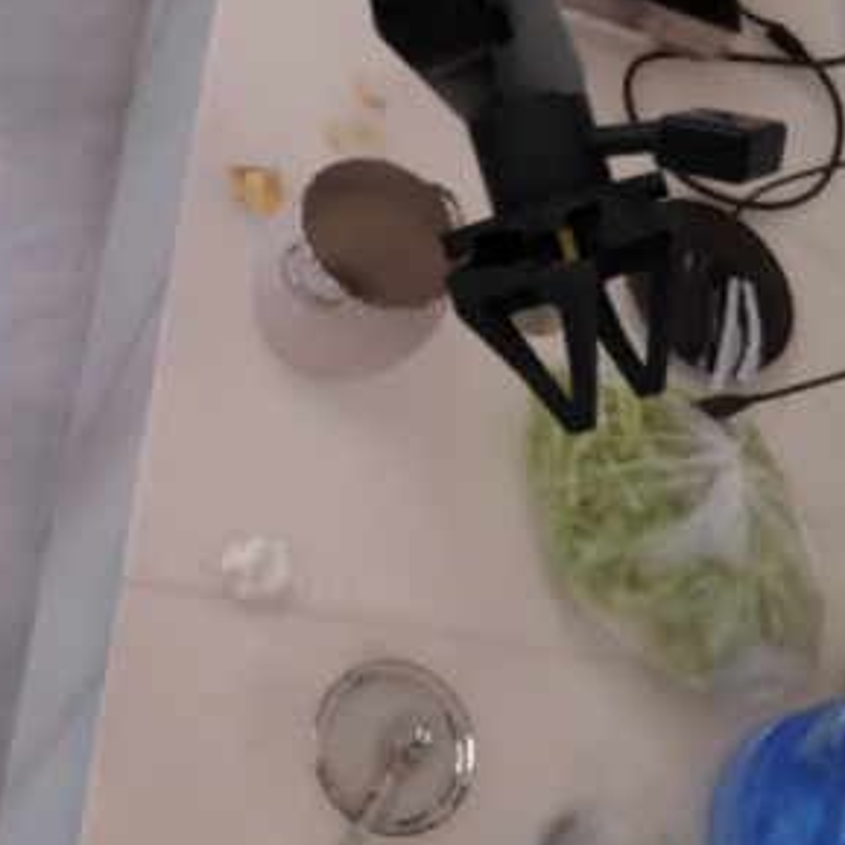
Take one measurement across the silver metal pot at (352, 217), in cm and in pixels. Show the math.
Real size: about 14.4 cm
Edges: (302, 376), (406, 170)
Size in the image = sqrt((406 - 302)^2 + (376 - 170)^2) = 231 px
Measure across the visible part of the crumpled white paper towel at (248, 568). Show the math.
Real size: about 4.1 cm
Edges: (219, 565), (292, 574)
Size in the image = sqrt((292 - 219)^2 + (574 - 565)^2) = 74 px
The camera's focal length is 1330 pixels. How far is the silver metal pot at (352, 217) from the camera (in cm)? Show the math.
Depth = focal length * real size / size in the image = 1330 * 14.4 / 231 = 82.9 cm
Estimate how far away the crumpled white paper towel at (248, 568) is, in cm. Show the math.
Depth = focal length * real size / size in the image = 1330 * 4.1 / 74 = 73.7 cm
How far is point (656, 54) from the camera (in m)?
1.157
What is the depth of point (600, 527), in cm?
88.1
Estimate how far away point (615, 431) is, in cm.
89.7
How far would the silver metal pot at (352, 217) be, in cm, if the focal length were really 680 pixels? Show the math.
Depth = focal length * real size / size in the image = 680 * 14.4 / 231 = 42.4 cm
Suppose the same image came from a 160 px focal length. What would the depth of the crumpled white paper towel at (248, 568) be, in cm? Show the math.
Depth = focal length * real size / size in the image = 160 * 4.1 / 74 = 8.9 cm
